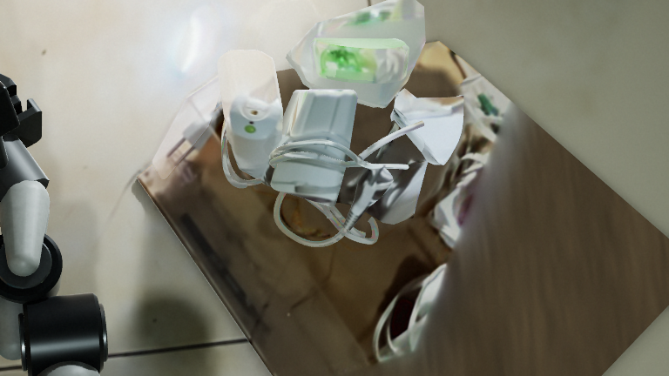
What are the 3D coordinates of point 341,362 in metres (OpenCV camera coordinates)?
(0.007, 0.177, 1.083)

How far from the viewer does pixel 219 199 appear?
3.511 feet

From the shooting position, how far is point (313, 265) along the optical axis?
1.088m

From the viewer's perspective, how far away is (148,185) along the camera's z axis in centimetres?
105.2

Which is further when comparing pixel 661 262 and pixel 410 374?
pixel 661 262

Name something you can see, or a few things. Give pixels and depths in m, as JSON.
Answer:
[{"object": "white gadget", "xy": [260, 92], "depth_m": 0.985}]

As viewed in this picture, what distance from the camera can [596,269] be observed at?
117.5cm

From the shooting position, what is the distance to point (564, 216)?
3.849 ft

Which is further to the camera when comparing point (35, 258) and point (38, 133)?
point (38, 133)

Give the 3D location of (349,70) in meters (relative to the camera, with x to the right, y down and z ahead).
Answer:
(0.015, -0.114, 1.031)

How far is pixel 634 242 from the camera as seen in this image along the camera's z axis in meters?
1.193

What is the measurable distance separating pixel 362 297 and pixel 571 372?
24.7 centimetres

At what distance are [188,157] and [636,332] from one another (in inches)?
20.76

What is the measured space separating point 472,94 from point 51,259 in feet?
1.725

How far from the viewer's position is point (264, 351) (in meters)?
1.063

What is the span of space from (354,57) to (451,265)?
10.02 inches

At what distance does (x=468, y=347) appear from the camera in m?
1.122

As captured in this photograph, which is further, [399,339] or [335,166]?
[399,339]
